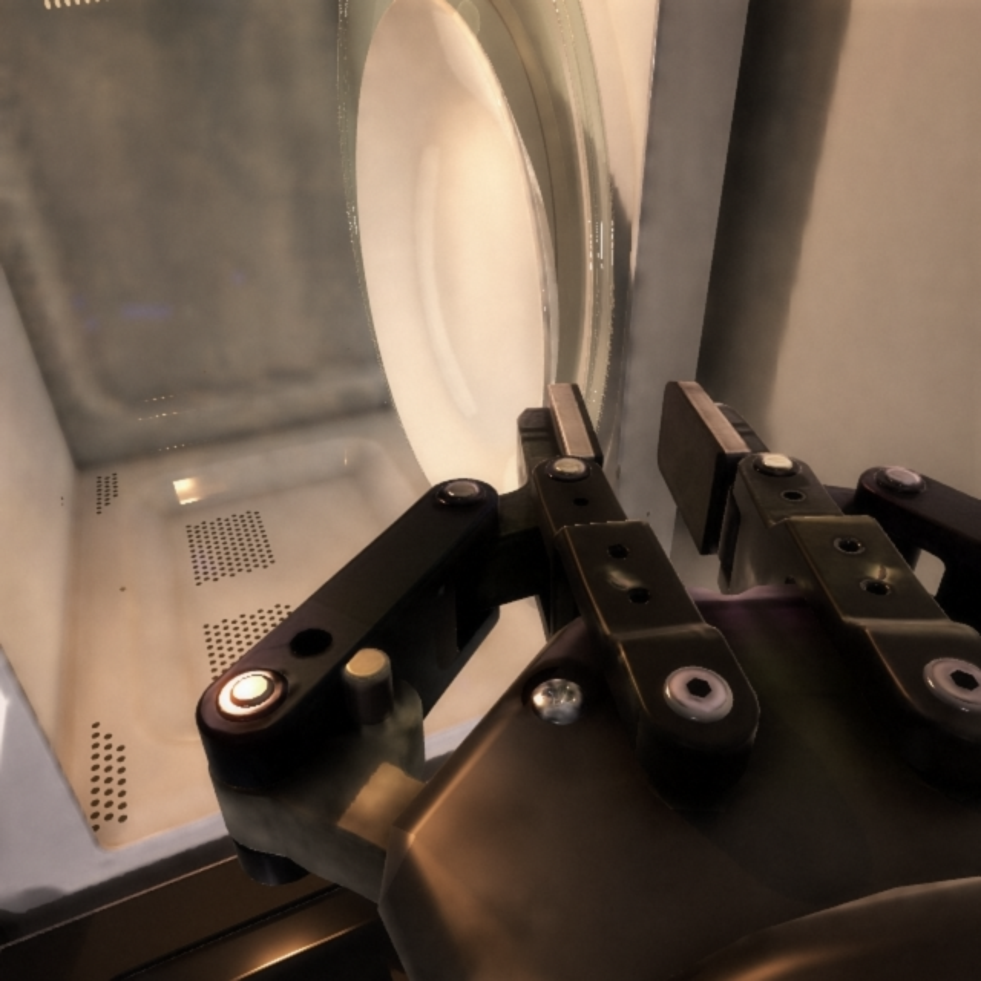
To be level with the spot at <848, 425>, the gripper must still advance 2.5 cm.
The distance between the lens and the spot at <82, 658> is 29.1 cm.
The spot at <322, 465> sits 30.4 cm from the gripper's fingertips.
The gripper-frame vertical offset from the gripper line to the spot at <82, 658> comes out to 13.4 cm down.
In the gripper's frame, the spot at <848, 425> sits relative to its pointing line, up or down, at 1.4 cm down.
In the left-right direction, the spot at <848, 425> is displaced from the claw by 6.9 cm right.
The left-right offset of the spot at <82, 658> with respect to the end effector is 18.8 cm left.
